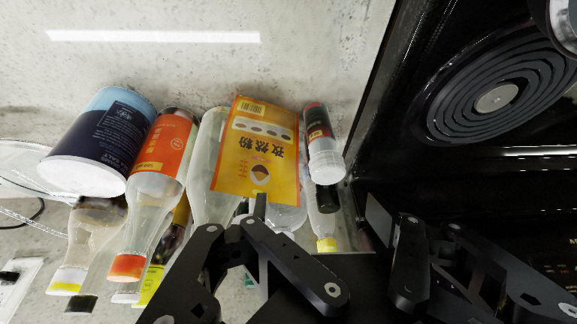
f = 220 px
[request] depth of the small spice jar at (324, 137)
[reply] Maybe 0.310 m.
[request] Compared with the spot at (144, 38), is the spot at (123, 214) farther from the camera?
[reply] Yes
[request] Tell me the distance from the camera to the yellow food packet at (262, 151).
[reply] Somewhere near 0.307 m.
